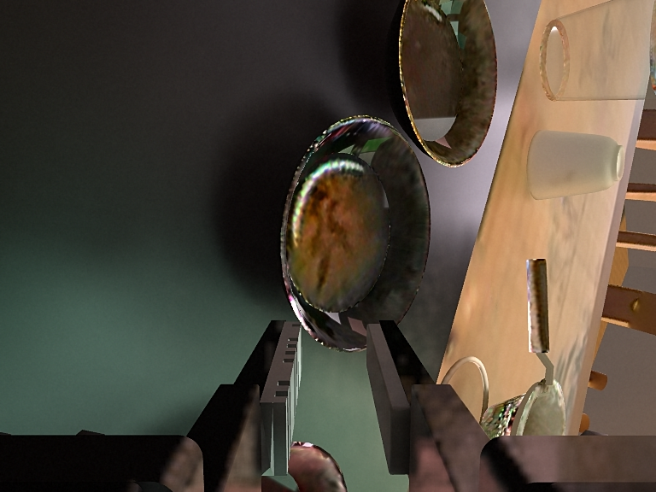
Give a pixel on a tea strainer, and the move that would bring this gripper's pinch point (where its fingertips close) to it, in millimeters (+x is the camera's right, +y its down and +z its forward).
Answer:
(541, 412), offset (128, 77, 170)

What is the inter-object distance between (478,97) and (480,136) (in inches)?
0.84

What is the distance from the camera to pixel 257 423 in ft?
0.224

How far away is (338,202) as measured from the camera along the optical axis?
0.176 m

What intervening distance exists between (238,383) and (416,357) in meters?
0.034

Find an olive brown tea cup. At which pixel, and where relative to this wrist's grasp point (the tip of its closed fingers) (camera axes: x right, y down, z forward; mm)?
[441, 37], offset (51, -120, 103)

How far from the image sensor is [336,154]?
173 millimetres

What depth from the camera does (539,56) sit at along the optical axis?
13.42 inches

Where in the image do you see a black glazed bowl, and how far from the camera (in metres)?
(354, 188), 0.182 metres

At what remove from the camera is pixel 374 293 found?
0.641 feet

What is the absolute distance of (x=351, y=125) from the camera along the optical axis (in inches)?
6.34

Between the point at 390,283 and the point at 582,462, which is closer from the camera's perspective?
the point at 582,462

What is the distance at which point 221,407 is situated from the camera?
0.063m

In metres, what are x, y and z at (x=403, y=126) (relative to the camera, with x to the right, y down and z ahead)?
(0.031, -0.049, 0.196)

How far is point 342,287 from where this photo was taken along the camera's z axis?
0.182 metres

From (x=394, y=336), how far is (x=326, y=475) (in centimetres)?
9.5

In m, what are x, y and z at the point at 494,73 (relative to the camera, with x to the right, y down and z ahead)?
(0.083, -0.086, 0.234)

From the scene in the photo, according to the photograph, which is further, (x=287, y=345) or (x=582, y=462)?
(x=287, y=345)

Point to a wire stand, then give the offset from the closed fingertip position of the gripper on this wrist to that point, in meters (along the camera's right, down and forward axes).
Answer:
(485,378), offset (0.104, 0.065, 0.201)

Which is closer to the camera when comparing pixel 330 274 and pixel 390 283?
pixel 330 274

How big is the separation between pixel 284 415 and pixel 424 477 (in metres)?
0.023
